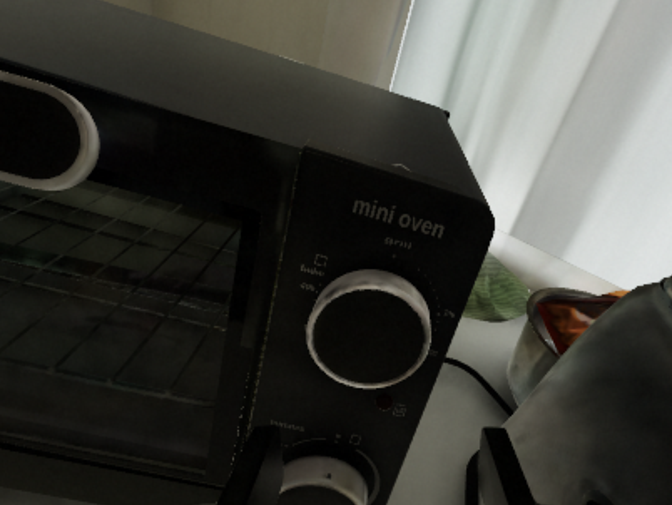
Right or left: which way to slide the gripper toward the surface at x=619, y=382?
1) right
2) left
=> 1
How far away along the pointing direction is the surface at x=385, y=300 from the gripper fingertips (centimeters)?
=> 1.4 cm
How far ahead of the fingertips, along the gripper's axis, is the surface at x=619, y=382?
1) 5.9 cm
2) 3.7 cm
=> 2
